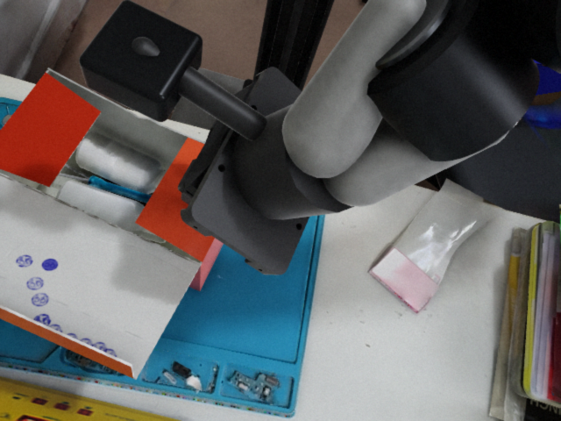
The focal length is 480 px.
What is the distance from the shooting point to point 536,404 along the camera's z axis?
430 millimetres

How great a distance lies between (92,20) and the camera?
1.438m

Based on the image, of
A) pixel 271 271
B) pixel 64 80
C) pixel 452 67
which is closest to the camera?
pixel 452 67

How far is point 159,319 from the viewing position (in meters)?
0.294

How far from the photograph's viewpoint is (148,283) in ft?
1.012

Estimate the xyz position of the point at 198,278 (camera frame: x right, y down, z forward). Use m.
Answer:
(-0.064, 0.053, 0.374)

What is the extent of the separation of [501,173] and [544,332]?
61.3cm

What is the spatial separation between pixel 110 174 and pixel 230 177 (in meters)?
0.211

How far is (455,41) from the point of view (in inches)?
6.31

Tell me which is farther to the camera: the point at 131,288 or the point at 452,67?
the point at 131,288

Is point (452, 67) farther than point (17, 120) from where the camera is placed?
No

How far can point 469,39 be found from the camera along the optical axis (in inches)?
6.37

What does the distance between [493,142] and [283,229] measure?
0.386ft

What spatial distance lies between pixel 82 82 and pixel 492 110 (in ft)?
4.557

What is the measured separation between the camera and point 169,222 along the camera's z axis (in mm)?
337

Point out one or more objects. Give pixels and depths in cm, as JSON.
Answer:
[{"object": "small circuit board", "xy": [261, 388], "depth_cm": 39.9}, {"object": "pink-white label", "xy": [401, 279], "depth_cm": 45.5}]

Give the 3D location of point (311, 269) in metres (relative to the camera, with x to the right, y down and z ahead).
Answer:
(0.029, 0.055, 0.443)

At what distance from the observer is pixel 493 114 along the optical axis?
0.176 metres
